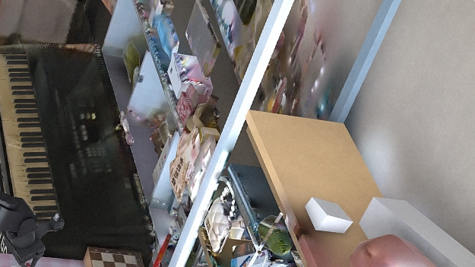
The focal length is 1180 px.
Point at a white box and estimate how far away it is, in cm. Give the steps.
Pixel: (324, 211)
Edge pixels: (307, 211), (351, 223)
Size in the image = sqrt((351 - 307)**2 + (223 - 211)**2) = 46 px
True size ~ 9.0 cm
Distance from the camera = focal length * true size / size in the image = 1180 * 9.0 / 46 = 230.9 cm
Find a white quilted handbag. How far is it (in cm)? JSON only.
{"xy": [223, 218], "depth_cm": 260.8}
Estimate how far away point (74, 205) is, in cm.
307.4
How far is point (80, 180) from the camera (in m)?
3.162
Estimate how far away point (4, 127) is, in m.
3.326
